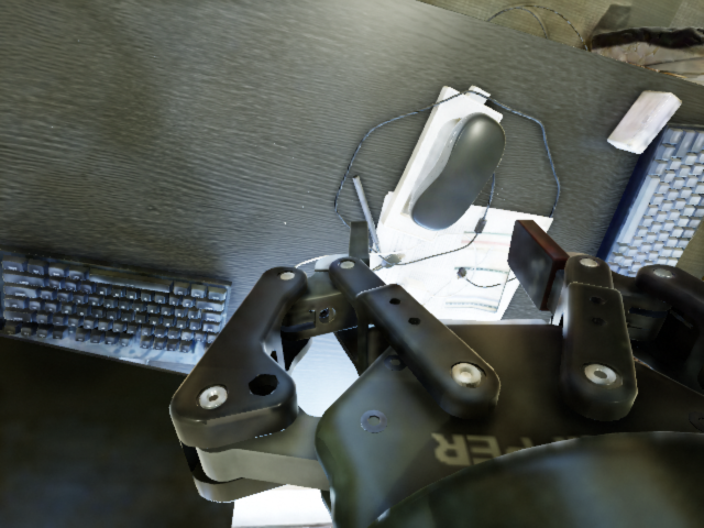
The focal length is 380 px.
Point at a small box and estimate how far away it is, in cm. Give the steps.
Position in the image: (646, 129)
Edges: (629, 109), (658, 131)
Size in the image = sqrt((658 - 629)^2 + (131 - 109)^2) = 36 px
True size ≈ 5.3 cm
Distance = focal length * true size / size in the image = 380 * 5.3 / 36 = 55.9 cm
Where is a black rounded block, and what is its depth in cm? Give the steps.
Position in the image: (472, 160)
Edges: (425, 228), (493, 117)
Size in the image = sqrt((493 - 425)^2 + (228 - 117)^2) = 130 px
True size ≈ 16.7 cm
Distance = focal length * true size / size in the image = 380 * 16.7 / 130 = 48.8 cm
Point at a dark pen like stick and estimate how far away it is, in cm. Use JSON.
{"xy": [365, 208], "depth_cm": 56.7}
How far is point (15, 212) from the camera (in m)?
0.501
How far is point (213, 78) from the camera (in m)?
0.463
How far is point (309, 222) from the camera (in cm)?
57.5
